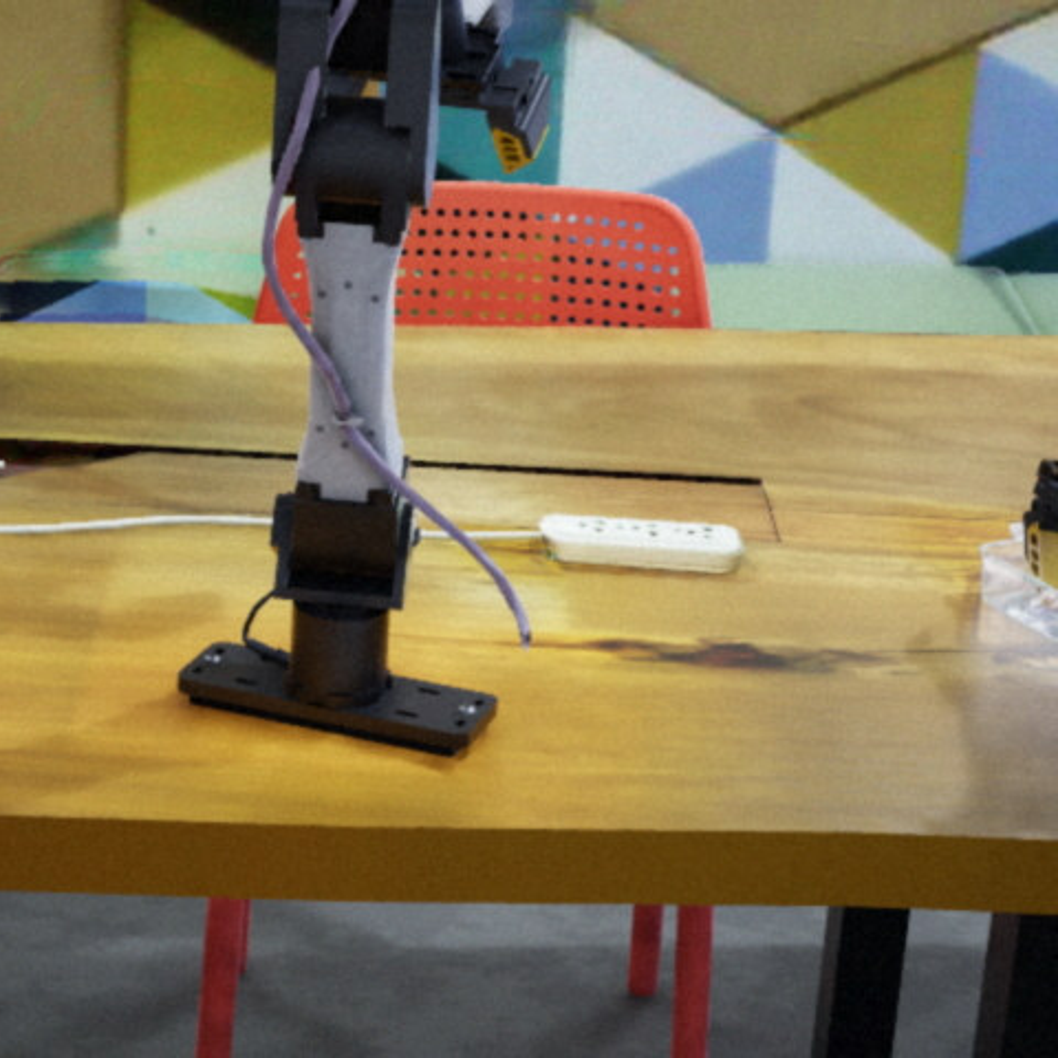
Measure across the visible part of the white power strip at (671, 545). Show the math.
Physical size ≈ 15.0 cm
Edge pixels: (540, 537), (744, 550)
Apparent size = √((744 - 540)² + (550 - 537)²) = 204 px
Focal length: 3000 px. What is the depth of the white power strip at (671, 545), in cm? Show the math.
Distance from the camera = focal length × physical size / apparent size = 3000 × 15.0 / 204 = 220.6 cm
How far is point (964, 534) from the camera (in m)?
2.305
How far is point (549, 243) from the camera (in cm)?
284.0
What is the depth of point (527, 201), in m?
2.832
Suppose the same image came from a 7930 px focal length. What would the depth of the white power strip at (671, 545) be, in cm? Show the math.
Distance from the camera = focal length × physical size / apparent size = 7930 × 15.0 / 204 = 583.1 cm
